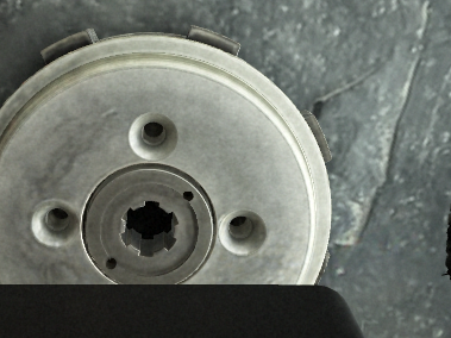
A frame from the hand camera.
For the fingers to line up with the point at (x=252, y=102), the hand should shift 13 mm right.
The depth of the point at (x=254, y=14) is 195 mm.
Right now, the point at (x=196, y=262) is 61 mm from the gripper tips.
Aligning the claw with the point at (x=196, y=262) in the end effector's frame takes 2 mm left and 32 mm down.
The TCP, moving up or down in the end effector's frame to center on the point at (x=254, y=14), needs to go 37 mm up.
